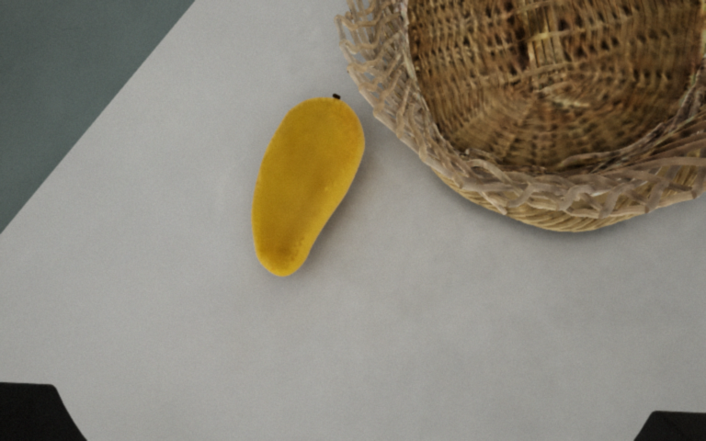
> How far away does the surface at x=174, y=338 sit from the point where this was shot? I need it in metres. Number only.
0.278
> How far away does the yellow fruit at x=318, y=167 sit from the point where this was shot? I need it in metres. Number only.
0.211
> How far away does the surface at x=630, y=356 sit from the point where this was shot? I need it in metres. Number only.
0.182
